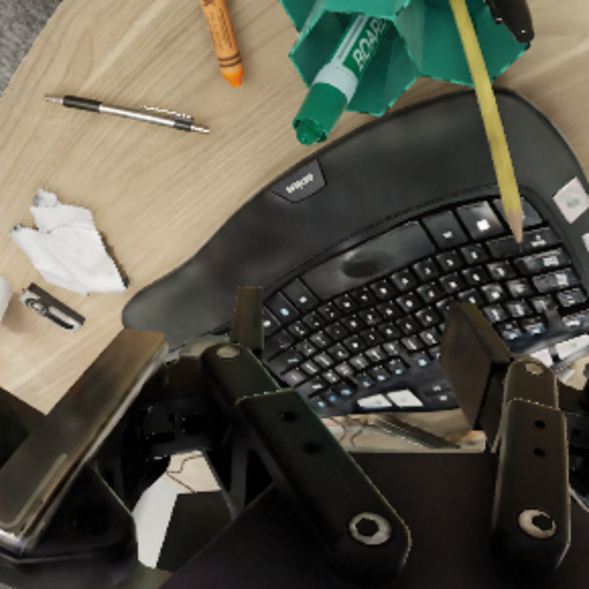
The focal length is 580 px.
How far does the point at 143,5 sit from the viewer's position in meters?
0.329

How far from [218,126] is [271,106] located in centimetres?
4.4

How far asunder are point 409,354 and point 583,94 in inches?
9.75

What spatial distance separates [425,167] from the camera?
35.5 cm

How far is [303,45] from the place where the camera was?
0.865 ft

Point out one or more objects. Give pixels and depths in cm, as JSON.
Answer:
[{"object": "yellow pencil", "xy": [478, 76], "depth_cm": 23.3}, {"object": "light grey cloth", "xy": [70, 250], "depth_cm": 52.5}]

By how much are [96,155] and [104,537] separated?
41.7cm

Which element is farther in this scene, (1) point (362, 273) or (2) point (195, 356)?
(1) point (362, 273)

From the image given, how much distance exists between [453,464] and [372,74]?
9.48 inches

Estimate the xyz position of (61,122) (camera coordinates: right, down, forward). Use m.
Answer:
(-0.181, -0.137, 0.418)

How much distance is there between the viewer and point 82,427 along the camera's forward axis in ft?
0.284

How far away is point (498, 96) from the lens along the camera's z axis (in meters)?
0.312

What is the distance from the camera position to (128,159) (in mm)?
436

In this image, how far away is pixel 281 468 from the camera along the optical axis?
85 millimetres

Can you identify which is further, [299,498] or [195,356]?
[195,356]

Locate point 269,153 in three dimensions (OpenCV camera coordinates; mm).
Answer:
(-18, -101, 406)

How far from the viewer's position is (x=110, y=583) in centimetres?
7.2

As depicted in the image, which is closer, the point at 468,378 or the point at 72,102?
the point at 468,378
